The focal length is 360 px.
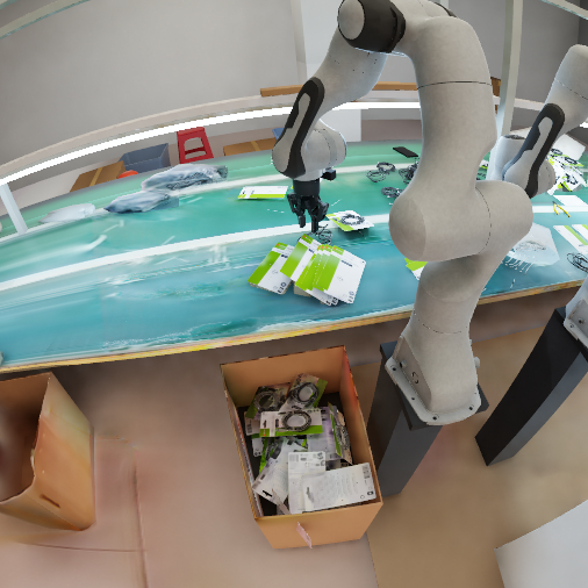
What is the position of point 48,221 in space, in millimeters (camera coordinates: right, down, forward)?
(-1163, -366, 1430)

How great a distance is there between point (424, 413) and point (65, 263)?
124.4cm

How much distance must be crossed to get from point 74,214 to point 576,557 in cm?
215.2

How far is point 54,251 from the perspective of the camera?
122.0cm

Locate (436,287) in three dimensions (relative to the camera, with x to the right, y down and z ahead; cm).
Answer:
(22.8, -1.2, 55.1)

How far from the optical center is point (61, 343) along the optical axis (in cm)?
82.6

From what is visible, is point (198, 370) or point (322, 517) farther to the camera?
point (198, 370)

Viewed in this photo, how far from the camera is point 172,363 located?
169.2 cm

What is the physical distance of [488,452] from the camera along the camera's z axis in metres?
1.175

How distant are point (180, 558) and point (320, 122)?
1430 mm

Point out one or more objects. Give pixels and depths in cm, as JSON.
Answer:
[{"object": "white green card", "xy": [341, 266], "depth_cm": 94.8}]

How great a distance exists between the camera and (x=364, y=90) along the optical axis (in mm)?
613

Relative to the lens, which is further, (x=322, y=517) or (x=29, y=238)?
(x=29, y=238)

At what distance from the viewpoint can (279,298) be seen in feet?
2.973

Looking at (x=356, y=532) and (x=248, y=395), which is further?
(x=248, y=395)

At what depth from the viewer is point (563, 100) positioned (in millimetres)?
560

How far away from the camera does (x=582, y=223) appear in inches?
45.60

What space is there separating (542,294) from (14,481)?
118.68 inches
